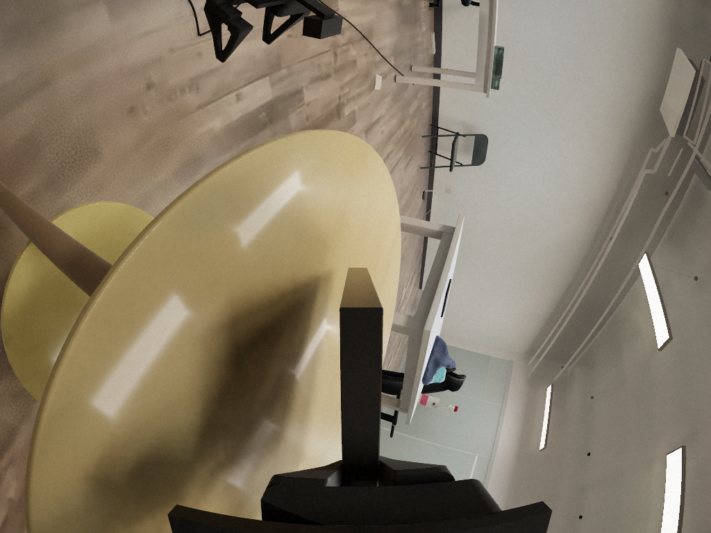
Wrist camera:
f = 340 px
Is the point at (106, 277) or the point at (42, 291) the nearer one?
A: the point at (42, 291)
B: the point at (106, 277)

B

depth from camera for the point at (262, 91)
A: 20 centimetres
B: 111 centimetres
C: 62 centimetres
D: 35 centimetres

B

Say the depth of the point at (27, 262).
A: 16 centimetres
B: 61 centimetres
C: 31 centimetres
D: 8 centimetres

C

